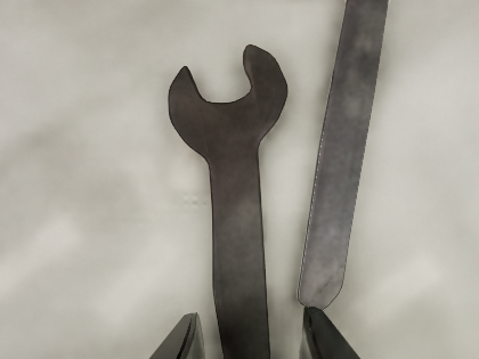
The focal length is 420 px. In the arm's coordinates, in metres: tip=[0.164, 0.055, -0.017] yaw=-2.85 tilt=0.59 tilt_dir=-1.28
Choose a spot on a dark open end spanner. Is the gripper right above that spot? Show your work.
Dark open end spanner: pixel (212, 131)
Going straight down, the gripper lands at: (251, 318)
Gap right in the image ≈ -0.009 m
Gap up in the image ≈ 0.054 m
Image right, in the arm's axes = (cos(yaw), sin(yaw)) = (cos(-2.85), sin(-2.85)) = (-0.958, -0.287)
Image up, in the arm's axes = (-sin(yaw), cos(yaw)) = (0.287, -0.958)
Move = gap right * image right + gap up * image up = -0.009 * (-0.958, -0.287) + 0.054 * (0.287, -0.958) = (0.024, -0.049) m
Goal = tip + move = (0.164, 0.055) + (0.024, -0.049) = (0.188, 0.006) m
Distance to move = sqrt(0.024^2 + (-0.049)^2) = 0.055 m
Lined up (within 0.02 m)? 0.055 >= 0.02, so no
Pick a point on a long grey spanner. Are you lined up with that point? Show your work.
Long grey spanner: pixel (348, 136)
Going straight down, the gripper lands at: (251, 318)
Gap right in the image ≈ 0.031 m
Gap up in the image ≈ 0.050 m
Image right, in the arm's axes = (cos(yaw), sin(yaw)) = (cos(-2.85), sin(-2.85)) = (-0.958, -0.287)
Image up, in the arm's axes = (-sin(yaw), cos(yaw)) = (0.287, -0.958)
Move = gap right * image right + gap up * image up = 0.031 * (-0.958, -0.287) + 0.050 * (0.287, -0.958) = (-0.015, -0.057) m
Goal = tip + move = (0.164, 0.055) + (-0.015, -0.057) = (0.149, -0.002) m
Distance to move = sqrt((-0.015)^2 + (-0.057)^2) = 0.059 m
Lined up (within 0.02 m)? 0.059 >= 0.02, so no
